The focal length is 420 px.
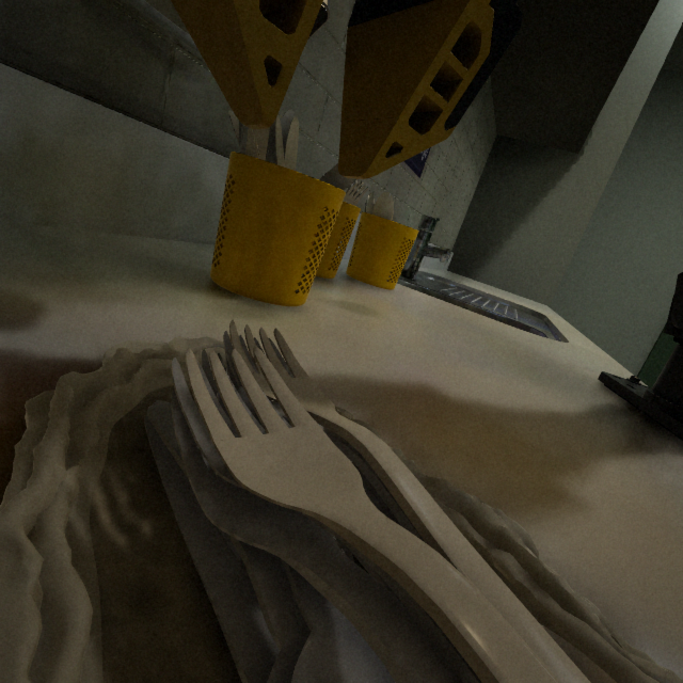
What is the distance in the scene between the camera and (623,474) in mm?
236

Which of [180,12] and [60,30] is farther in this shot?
[60,30]

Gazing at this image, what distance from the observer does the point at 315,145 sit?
27.55 inches

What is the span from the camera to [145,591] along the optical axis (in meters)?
0.08

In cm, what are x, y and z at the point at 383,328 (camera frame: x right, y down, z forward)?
(4.0, -1.3, 39.7)

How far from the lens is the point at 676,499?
0.23 m

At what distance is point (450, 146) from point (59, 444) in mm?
1635

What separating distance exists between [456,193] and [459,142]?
34.4 cm

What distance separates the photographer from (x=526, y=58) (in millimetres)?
1400

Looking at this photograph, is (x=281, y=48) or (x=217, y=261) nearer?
(x=281, y=48)

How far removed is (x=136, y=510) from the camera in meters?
0.10

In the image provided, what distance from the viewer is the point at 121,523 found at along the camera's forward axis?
0.316ft

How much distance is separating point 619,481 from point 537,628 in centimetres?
19.8

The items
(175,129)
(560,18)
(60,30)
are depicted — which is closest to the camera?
(60,30)

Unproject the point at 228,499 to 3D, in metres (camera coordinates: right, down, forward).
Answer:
(-0.021, 0.030, 0.081)

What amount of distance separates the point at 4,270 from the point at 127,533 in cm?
20.6

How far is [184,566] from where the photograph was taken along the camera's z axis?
0.289 feet

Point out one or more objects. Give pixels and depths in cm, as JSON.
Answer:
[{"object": "fork", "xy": [319, 476], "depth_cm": 7.8}, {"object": "yellow utensil cup", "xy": [281, 236], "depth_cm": 31.9}]
